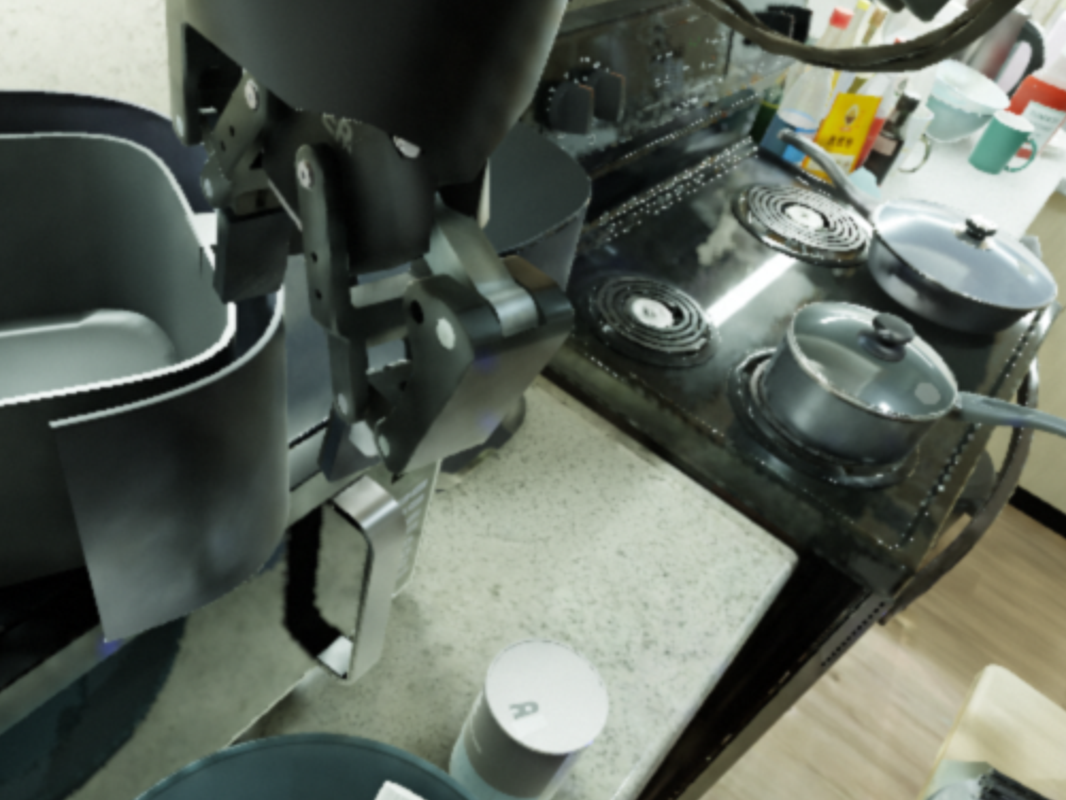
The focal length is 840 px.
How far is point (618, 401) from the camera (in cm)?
97.3
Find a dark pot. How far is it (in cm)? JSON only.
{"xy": [837, 424], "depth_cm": 89.5}
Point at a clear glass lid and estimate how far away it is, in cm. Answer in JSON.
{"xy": [920, 381], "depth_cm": 89.0}
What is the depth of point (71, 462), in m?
0.310
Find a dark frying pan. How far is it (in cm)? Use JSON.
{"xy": [922, 294], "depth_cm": 115.0}
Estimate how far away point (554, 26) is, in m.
0.148
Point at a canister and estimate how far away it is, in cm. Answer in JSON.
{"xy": [522, 690], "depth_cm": 57.8}
